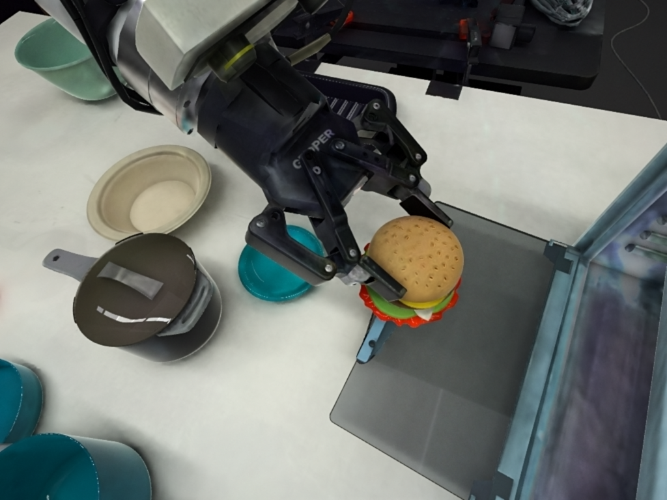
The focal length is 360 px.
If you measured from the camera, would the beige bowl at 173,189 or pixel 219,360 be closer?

pixel 219,360

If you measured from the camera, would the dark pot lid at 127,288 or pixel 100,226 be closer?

the dark pot lid at 127,288

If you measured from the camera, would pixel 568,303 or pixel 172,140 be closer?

pixel 568,303

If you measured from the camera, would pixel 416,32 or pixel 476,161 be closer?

pixel 476,161

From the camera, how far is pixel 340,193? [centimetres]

23.6 cm

